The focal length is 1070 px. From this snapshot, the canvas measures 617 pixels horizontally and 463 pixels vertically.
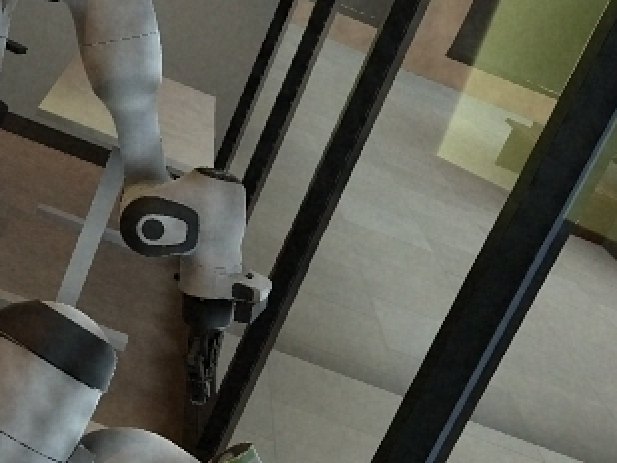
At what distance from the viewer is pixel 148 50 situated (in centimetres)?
141.8

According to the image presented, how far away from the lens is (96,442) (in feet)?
2.840

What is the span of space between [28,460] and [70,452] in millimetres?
48

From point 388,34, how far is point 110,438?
1.982 metres

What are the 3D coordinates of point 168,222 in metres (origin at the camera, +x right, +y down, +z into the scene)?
(-0.192, -0.012, 1.462)

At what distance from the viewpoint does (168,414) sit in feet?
11.338

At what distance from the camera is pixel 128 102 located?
1.466 meters

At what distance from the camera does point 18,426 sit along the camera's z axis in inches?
31.75

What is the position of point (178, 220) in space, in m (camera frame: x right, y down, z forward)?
(-0.179, -0.015, 1.464)

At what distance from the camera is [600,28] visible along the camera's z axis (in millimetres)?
1402

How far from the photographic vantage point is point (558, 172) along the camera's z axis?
1.425 m

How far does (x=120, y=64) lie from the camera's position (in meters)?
1.404

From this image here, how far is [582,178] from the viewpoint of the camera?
1.424 m

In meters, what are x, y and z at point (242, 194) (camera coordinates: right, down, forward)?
(-0.093, -0.052, 1.504)
